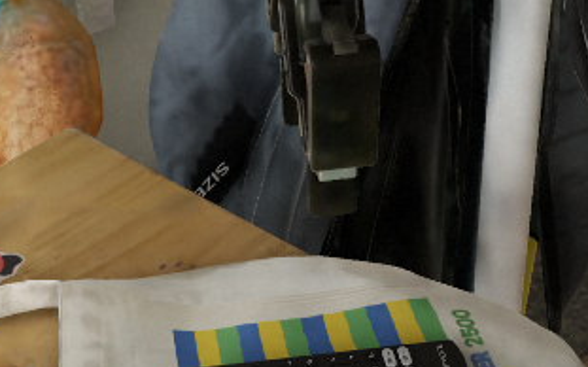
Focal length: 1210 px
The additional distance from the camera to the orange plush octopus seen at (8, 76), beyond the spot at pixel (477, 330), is 76.2 centimetres.
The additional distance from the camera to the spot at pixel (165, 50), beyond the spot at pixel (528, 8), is 17.9 centimetres.
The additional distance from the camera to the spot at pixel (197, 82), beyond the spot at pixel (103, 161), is 16.8 centimetres.
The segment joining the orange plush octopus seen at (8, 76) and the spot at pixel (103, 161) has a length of 64.3 centimetres.
